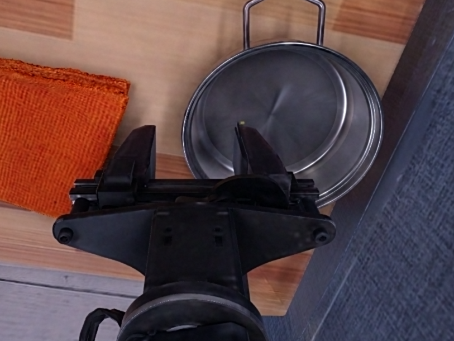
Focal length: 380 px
[INFO] left/right shift for the spot at x=110, y=2: 0.043 m left
[INFO] axial distance tip to the spot at x=110, y=2: 0.027 m
[INFO] wrist frame vert delta from the gripper axis to the spot at x=110, y=2: 0.066 m up
